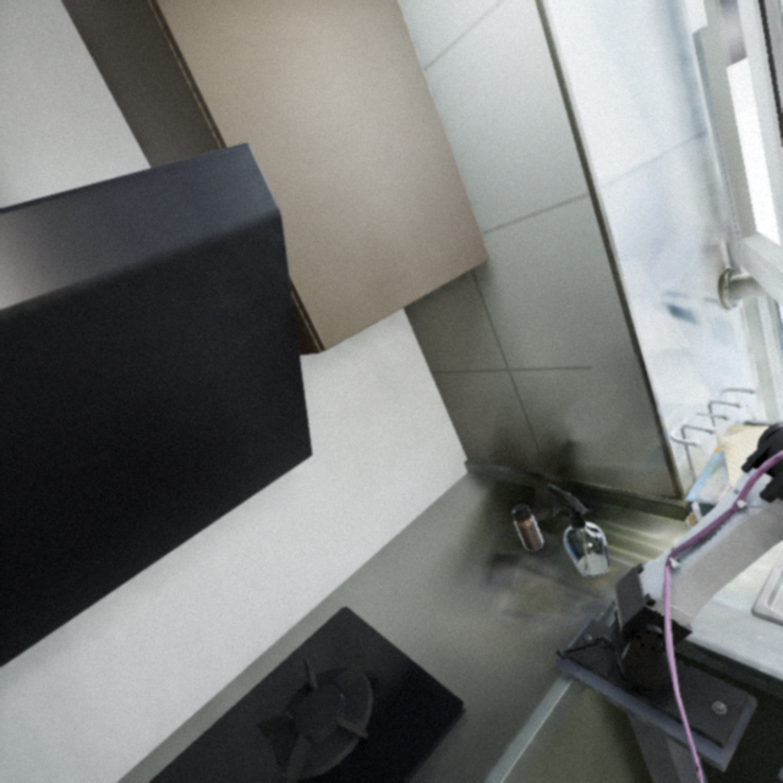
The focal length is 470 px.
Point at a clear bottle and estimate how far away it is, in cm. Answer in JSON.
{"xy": [589, 557], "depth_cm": 83.1}
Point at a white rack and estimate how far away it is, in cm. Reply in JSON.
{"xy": [695, 444], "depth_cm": 74.9}
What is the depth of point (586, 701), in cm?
76.2
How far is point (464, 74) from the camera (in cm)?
78.9
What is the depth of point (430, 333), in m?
1.209
